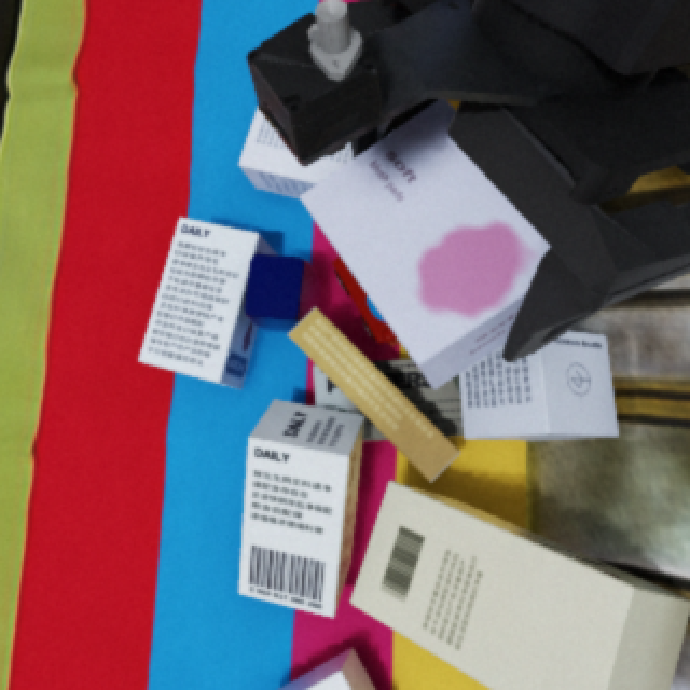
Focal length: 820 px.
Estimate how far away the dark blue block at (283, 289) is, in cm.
37.2
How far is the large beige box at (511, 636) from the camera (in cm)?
27.0
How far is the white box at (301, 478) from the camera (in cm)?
32.2
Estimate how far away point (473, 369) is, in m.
0.331
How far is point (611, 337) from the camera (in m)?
0.325
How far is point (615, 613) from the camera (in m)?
0.252
